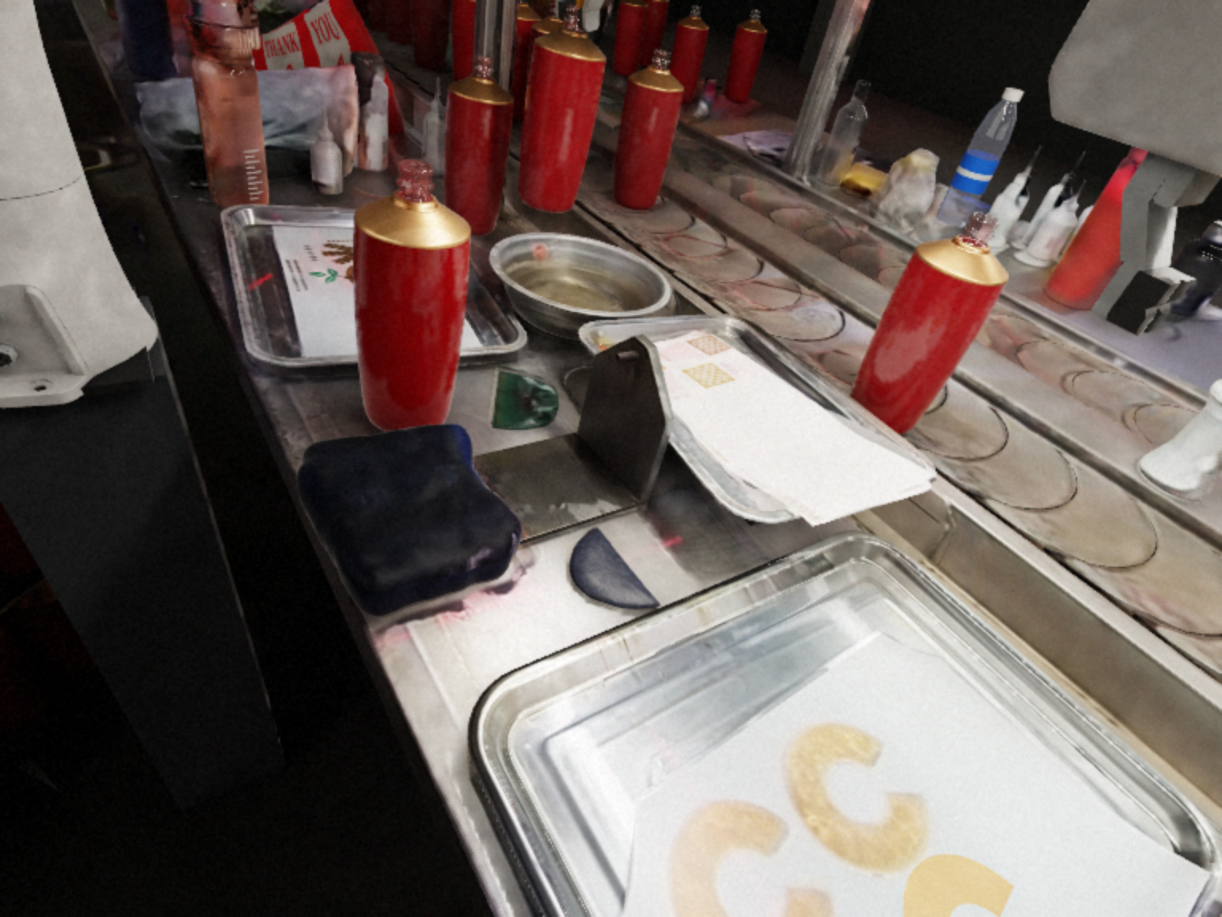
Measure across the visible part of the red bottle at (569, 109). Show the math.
Physical size ≈ 8.0 cm
Edge pixels: (525, 102), (596, 114)
Apparent size = √((596 - 525)² + (114 - 102)²) = 72 px
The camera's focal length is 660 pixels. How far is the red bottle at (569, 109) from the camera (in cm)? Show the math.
Distance from the camera = focal length · physical size / apparent size = 660 · 8.0 / 72 = 73.3 cm
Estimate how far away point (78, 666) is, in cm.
91.2
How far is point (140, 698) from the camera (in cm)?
77.3
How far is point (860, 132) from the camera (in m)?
1.308
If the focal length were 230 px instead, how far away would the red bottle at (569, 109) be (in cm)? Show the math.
Distance from the camera = focal length · physical size / apparent size = 230 · 8.0 / 72 = 25.6 cm
